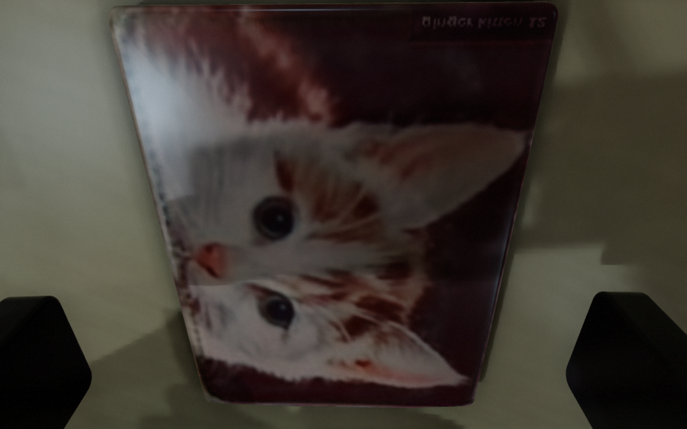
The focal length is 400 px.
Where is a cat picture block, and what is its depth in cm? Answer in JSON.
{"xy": [319, 211], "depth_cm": 8.1}
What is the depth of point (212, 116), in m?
0.07
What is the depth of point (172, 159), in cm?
7.7
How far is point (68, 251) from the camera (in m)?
0.10
